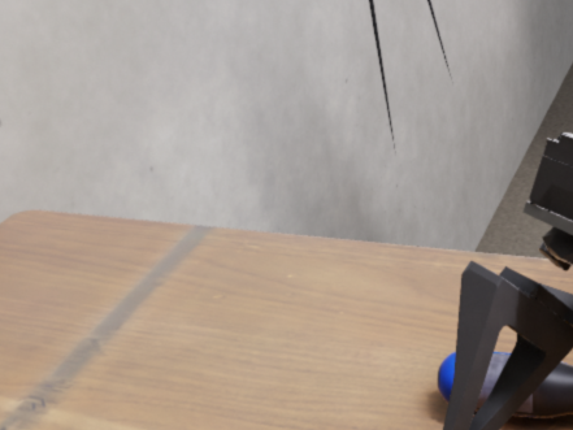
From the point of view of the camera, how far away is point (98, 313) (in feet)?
1.949

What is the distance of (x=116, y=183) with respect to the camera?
35.01 inches

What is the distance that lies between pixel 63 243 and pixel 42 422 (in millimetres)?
228

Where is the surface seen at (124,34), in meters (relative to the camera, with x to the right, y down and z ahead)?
(-0.176, -0.196, 0.887)

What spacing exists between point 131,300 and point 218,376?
0.127m

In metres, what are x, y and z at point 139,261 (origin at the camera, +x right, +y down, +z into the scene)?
(-0.117, 0.038, 0.646)

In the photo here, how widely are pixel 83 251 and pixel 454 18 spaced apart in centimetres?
132.2

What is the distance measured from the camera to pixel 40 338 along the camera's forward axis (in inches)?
22.93

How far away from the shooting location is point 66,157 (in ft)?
2.712

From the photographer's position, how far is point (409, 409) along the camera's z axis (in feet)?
1.443

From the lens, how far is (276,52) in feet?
3.784

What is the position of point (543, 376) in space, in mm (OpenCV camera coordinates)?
(107, 67, 319)

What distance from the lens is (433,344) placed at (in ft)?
1.583

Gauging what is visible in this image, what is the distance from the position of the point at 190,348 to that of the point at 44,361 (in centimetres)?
10.6

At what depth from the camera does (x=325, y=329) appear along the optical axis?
51.9 cm

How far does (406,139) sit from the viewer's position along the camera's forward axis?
1.590 meters

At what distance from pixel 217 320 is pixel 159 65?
1.534 ft
